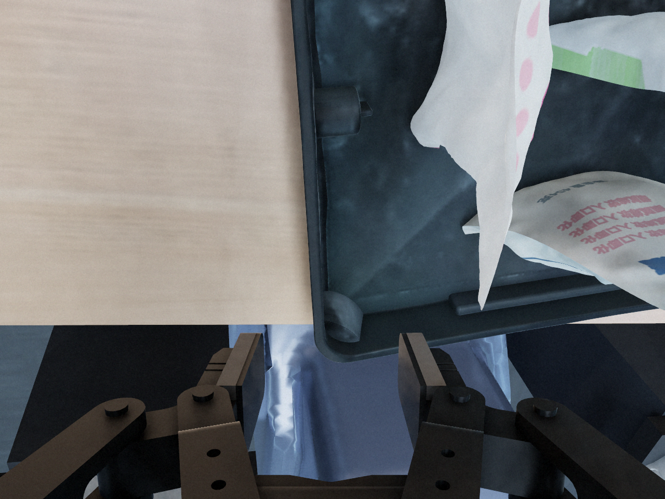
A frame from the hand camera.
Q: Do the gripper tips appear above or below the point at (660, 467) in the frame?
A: In the frame, the gripper tips are above the point at (660, 467).
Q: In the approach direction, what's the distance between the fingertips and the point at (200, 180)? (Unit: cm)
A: Still 9.5 centimetres.
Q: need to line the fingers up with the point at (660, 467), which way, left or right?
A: Right, no doubt.
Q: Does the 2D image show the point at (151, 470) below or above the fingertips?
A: The point at (151, 470) appears below the fingertips in the 2D image.
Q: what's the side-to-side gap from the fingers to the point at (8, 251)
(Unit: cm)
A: My estimate is 15.2 centimetres left.
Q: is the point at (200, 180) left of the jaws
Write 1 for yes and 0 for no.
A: 1
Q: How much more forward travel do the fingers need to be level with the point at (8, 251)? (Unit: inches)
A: About 3.5 inches.
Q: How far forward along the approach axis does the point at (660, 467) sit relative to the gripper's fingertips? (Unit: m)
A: Estimated 0.241 metres.
